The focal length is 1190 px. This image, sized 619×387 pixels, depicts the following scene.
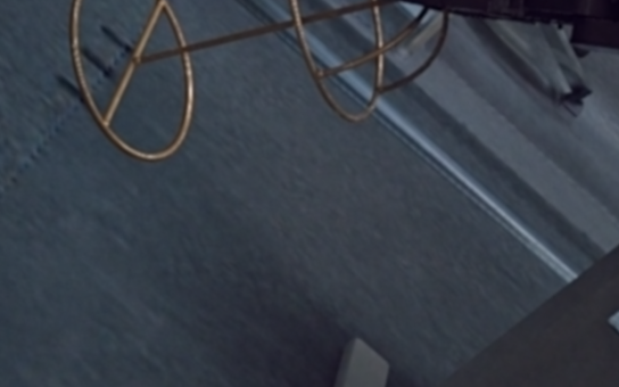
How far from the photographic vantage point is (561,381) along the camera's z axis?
4.015ft

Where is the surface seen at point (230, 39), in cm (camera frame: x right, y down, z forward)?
(-5.9, -11.5, 88.2)

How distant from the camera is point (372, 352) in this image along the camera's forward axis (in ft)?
5.104

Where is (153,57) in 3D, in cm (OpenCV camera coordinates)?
(-12.0, -10.4, 91.1)

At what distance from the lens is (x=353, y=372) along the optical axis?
149.4cm

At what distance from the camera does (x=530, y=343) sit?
1.173 m

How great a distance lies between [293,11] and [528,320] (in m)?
0.543

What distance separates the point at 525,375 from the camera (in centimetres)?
118.8

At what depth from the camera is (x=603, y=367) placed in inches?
47.51

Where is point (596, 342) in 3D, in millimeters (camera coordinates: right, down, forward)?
(284, 146, 1195)

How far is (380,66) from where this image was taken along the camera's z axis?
2.975 feet

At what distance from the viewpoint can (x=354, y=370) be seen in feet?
4.917

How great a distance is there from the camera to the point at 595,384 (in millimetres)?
1218
